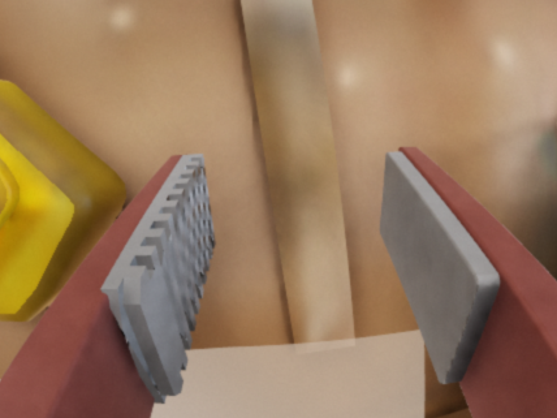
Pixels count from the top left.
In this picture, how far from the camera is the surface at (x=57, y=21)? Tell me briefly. Looks like 9.2 centimetres.
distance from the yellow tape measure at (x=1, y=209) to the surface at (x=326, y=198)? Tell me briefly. Around 8.2 centimetres.
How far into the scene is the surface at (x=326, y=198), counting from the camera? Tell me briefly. Close to 9.9 centimetres.
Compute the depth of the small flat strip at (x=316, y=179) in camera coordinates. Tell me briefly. 9.8 centimetres.
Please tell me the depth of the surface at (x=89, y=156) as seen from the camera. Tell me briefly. It's roughly 9.5 centimetres from the lens.
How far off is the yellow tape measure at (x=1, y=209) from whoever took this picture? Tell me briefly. 7.5 centimetres.
